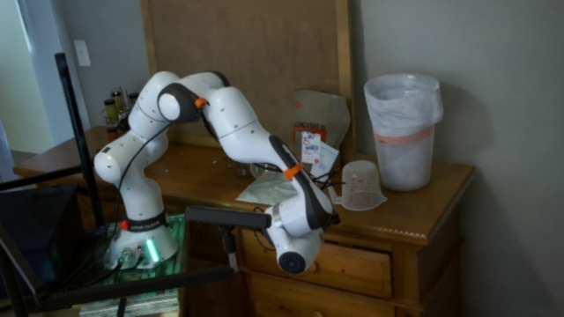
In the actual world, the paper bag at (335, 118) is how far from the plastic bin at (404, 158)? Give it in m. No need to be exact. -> 0.3
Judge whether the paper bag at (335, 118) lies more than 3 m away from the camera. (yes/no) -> no
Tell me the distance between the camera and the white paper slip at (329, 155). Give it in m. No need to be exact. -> 2.2
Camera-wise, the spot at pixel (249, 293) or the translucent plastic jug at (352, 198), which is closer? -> translucent plastic jug at (352, 198)
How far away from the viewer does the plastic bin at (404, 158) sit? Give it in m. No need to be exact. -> 2.1
